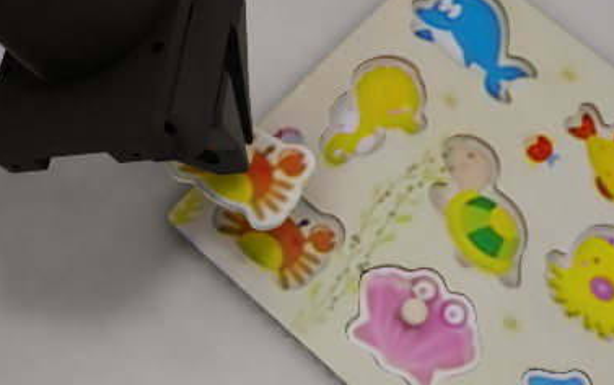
* **the spot at pixel (x=51, y=198) observed depth:** 0.392 m
* **real distance the spot at pixel (x=116, y=328) to the spot at pixel (x=411, y=106):** 0.182 m
* **the spot at pixel (x=331, y=354) to the spot at pixel (x=51, y=198) dist:** 0.152 m
* **the spot at pixel (x=331, y=354) camera distance:** 0.366 m
